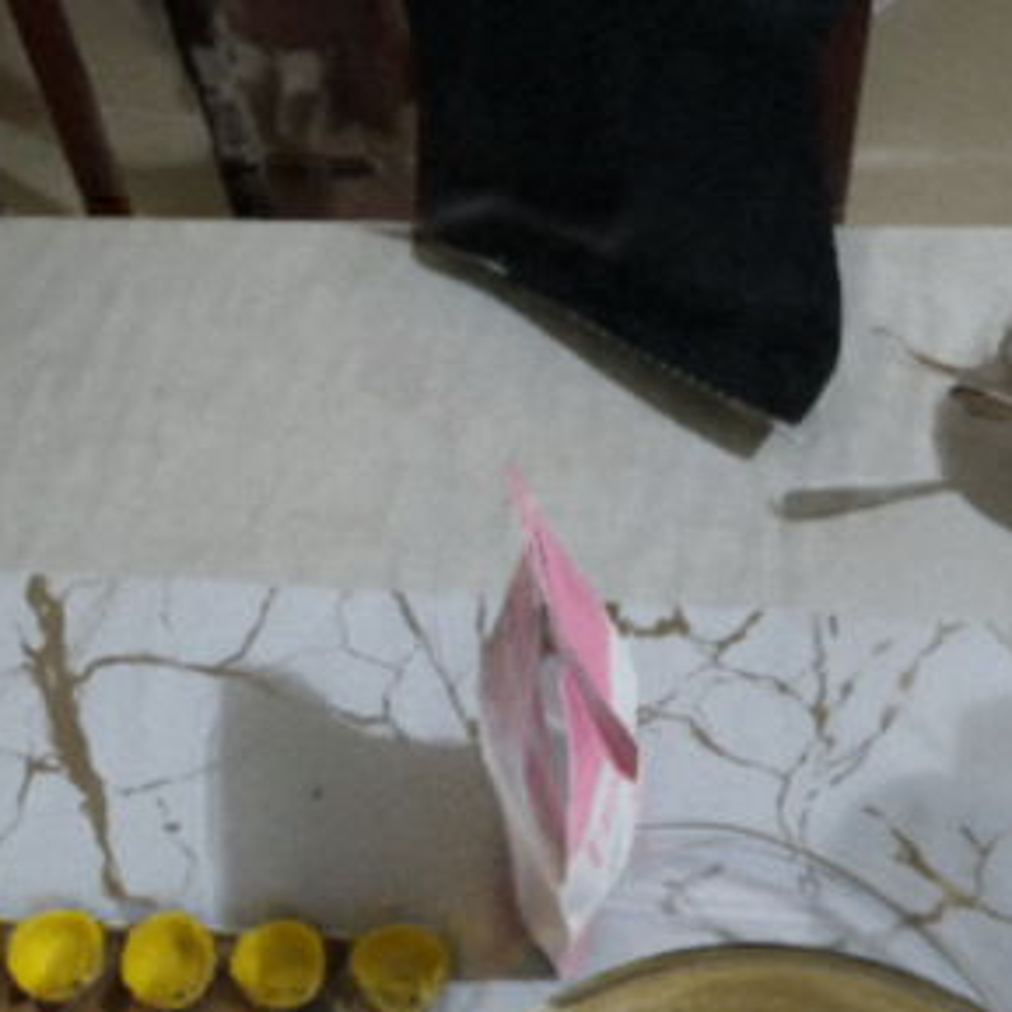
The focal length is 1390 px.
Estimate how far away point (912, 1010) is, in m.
0.462
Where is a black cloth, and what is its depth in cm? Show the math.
Location: (607, 110)
Edges: (417, 101), (822, 141)
Span in the image = √((822 − 417)² + (141 − 101)²) = 407 px
True span ≈ 26.5 cm
Depth = focal length × true span ÷ span in the image = 1390 × 26.5 ÷ 407 = 90.5 cm
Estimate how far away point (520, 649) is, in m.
0.505
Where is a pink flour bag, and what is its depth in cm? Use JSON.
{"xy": [537, 751], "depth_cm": 46.7}
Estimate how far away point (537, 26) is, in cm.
89.0
